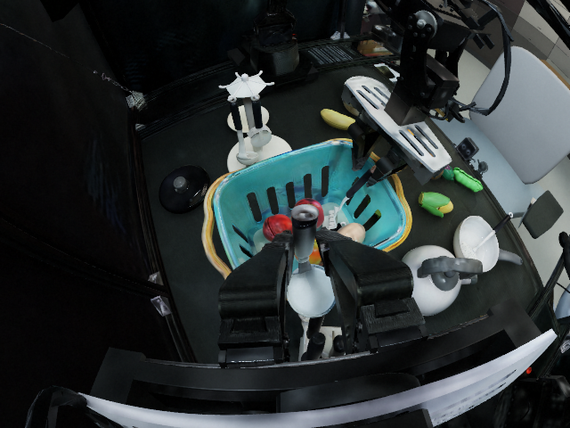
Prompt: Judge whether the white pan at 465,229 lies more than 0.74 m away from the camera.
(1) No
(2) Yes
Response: (1)

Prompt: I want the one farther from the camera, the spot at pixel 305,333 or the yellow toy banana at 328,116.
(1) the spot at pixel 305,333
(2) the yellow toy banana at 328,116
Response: (2)

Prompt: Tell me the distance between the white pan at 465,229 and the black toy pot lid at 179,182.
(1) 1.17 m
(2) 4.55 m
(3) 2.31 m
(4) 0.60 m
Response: (4)

